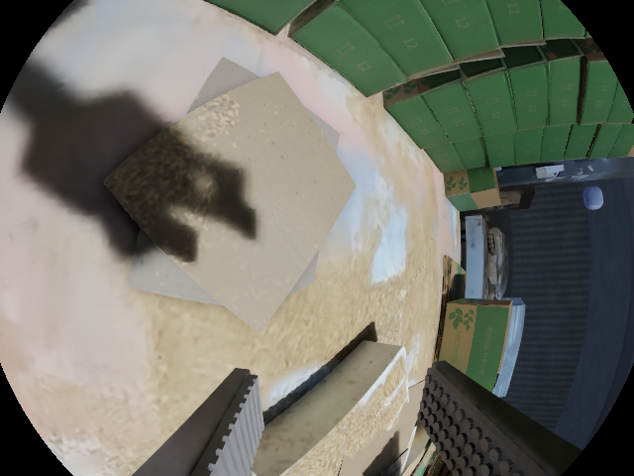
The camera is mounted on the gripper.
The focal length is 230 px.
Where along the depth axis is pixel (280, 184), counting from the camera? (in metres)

about 0.22 m

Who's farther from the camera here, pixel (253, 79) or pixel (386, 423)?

pixel (386, 423)

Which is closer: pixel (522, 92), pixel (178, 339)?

pixel (178, 339)

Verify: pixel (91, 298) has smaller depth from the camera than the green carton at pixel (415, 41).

yep

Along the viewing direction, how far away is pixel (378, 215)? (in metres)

about 0.37 m

